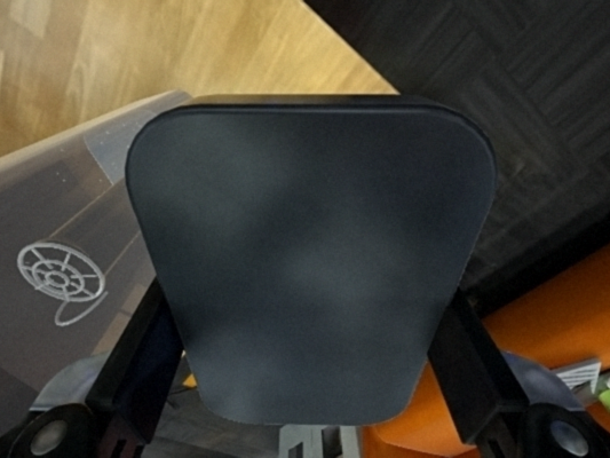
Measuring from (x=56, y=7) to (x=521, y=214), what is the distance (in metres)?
1.53

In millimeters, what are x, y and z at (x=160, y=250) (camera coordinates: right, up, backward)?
(-34, -5, -67)

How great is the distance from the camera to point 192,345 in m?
0.09

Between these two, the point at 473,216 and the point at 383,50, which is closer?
the point at 473,216

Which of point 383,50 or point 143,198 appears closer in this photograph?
point 143,198

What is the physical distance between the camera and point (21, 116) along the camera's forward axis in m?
0.29

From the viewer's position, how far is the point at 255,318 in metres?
0.08

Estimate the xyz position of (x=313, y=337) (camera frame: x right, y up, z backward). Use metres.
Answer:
(0.002, -0.032, -0.084)

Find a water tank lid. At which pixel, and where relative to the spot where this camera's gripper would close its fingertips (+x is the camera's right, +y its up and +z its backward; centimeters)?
(278, 305), offset (-0.7, -0.4, 2.3)

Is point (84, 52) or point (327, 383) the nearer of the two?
point (327, 383)

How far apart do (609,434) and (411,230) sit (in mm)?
52

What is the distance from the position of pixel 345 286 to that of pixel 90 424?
5.7cm

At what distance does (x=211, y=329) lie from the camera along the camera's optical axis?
8.2cm

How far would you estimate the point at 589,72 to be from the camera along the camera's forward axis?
951 millimetres

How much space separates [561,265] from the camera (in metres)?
1.42

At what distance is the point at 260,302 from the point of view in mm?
76

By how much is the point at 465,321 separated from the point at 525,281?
179.1 cm

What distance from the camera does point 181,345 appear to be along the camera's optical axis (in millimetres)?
86
